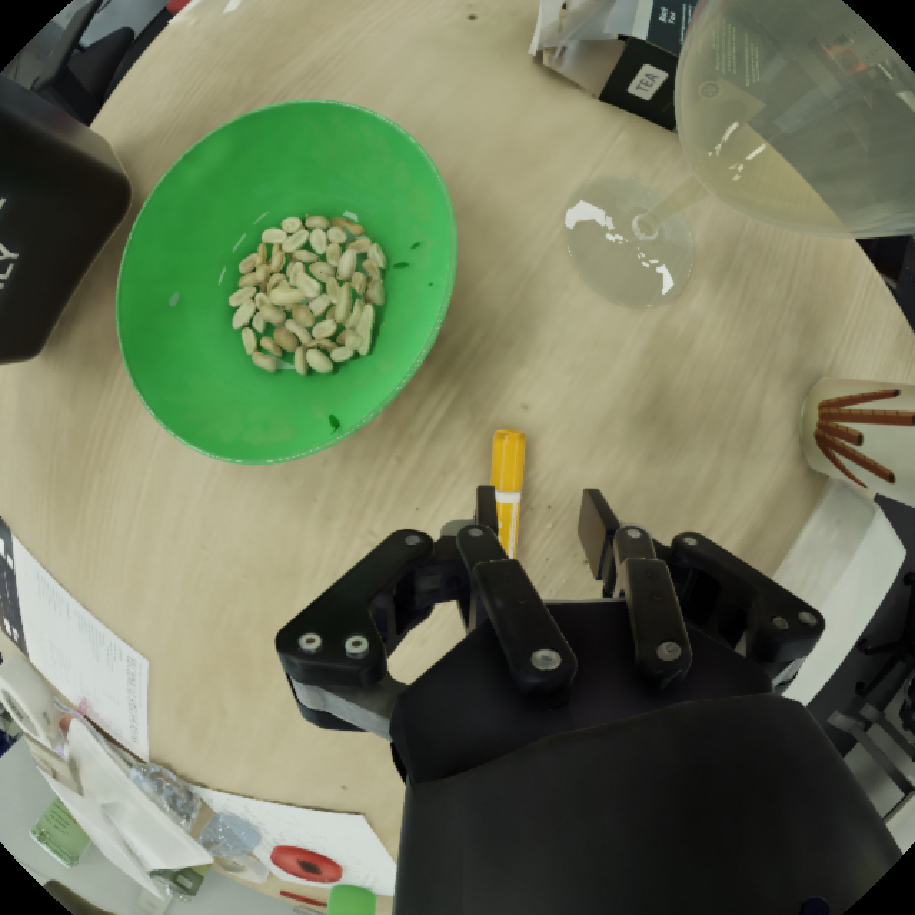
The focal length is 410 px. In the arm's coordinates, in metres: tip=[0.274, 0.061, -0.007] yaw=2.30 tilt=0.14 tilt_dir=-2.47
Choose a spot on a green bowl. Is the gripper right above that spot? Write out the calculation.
Green bowl: at (163, 368)
Where the gripper would land: (522, 484)
Offset right in the picture ≈ -0.174 m
Offset up in the picture ≈ 0.059 m
Picture right, in the arm's axes = (cos(yaw), sin(yaw)) = (cos(2.30), sin(2.30)) = (-0.666, 0.746)
Picture up, in the arm's axes = (-sin(yaw), cos(yaw)) = (-0.746, -0.666)
Move = offset right × picture right + offset up × picture up = -0.174 × (-0.666, 0.746) + 0.059 × (-0.746, -0.666) = (0.072, -0.169) m
New position = tip + move = (0.274, 0.061) + (0.072, -0.169) = (0.346, -0.108) m
Length of the move = √(0.072² + (-0.169)²) = 0.184 m
Lined up (within 0.02 m)? 0.184 ≥ 0.02, so no
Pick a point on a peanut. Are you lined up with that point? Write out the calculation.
Peanut: at (325, 365)
Where the gripper would land: (522, 484)
Offset right in the picture ≈ -0.100 m
Offset up in the picture ≈ 0.057 m
Picture right, in the arm's axes = (cos(yaw), sin(yaw)) = (cos(2.30), sin(2.30)) = (-0.666, 0.746)
Picture up, in the arm's axes = (-sin(yaw), cos(yaw)) = (-0.746, -0.666)
Move = offset right × picture right + offset up × picture up = -0.100 × (-0.666, 0.746) + 0.057 × (-0.746, -0.666) = (0.024, -0.113) m
New position = tip + move = (0.274, 0.061) + (0.024, -0.113) = (0.298, -0.052) m
Length of the move = √(0.024² + (-0.113)²) = 0.116 m
Lined up (within 0.02 m)? 0.116 ≥ 0.02, so no
